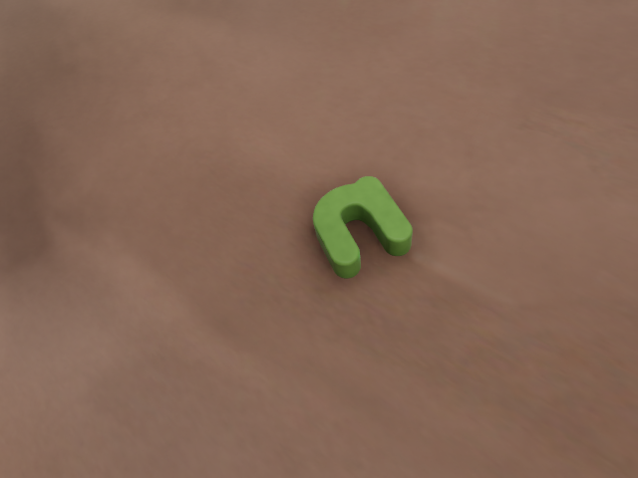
Quick one: the surface at (x=492, y=44) or the surface at (x=53, y=263), which is farther out from the camera?
Answer:
The surface at (x=492, y=44).
am i right that the surface at (x=28, y=223) is further from camera than the surface at (x=466, y=239)
(Y/N)
Answer:
Y.
nearer the camera? the surface at (x=573, y=273) or the surface at (x=260, y=33)
Answer:
The surface at (x=573, y=273).
From the viewpoint of this shot, is the surface at (x=56, y=288) under 10 in away? (Y/N)
Answer:
Y.
Quick check: how far is the surface at (x=56, y=288) from the surface at (x=466, y=239), in inches?
Answer:
4.9 in.
